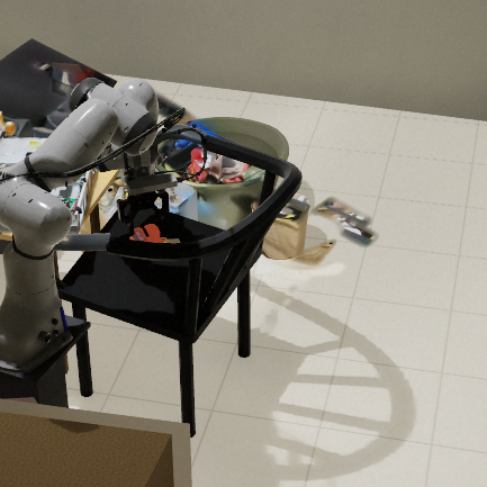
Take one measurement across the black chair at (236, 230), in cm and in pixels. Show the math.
Actual size: about 56.1 cm
Opposite edges: (138, 327), (300, 169)
Size in pixels = sqrt((300 - 138)^2 + (327 - 169)^2) = 226 px
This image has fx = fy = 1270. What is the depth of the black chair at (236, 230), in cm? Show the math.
Depth = focal length * actual size / size in pixels = 1270 * 56.1 / 226 = 315.3 cm
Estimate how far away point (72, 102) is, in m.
2.872
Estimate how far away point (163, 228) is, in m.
3.506
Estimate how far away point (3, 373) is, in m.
2.786
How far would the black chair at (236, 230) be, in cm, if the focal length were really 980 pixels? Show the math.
Depth = focal length * actual size / size in pixels = 980 * 56.1 / 226 = 243.3 cm
